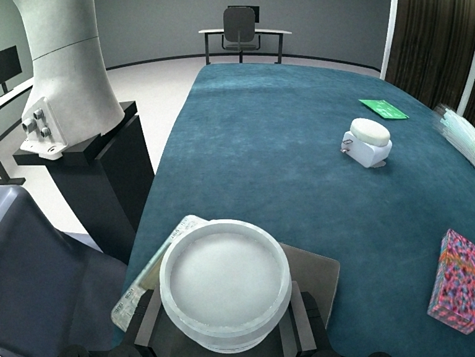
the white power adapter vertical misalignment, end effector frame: up by 2.9cm
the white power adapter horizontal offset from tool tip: right by 16.0cm
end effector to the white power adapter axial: 16.6cm
